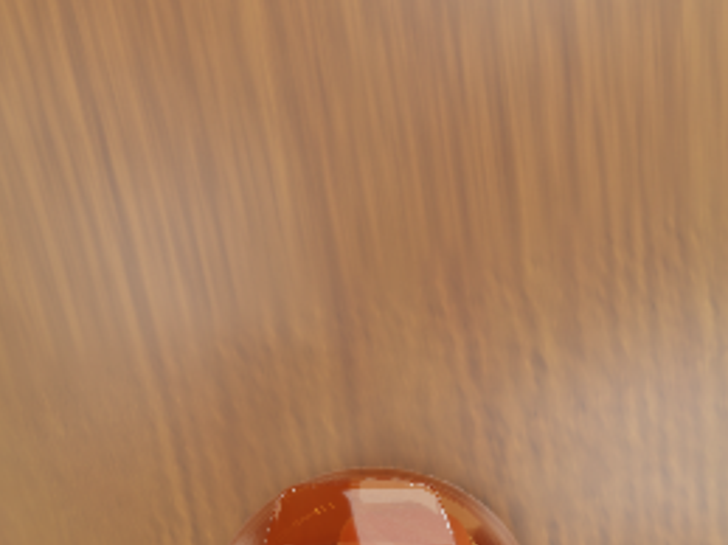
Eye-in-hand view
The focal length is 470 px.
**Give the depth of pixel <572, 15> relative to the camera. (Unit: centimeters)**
10.5 cm

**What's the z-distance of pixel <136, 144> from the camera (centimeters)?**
10.8 cm

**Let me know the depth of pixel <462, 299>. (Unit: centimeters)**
10.5 cm

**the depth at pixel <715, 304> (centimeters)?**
10.4 cm

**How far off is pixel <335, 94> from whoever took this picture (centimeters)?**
10.7 cm

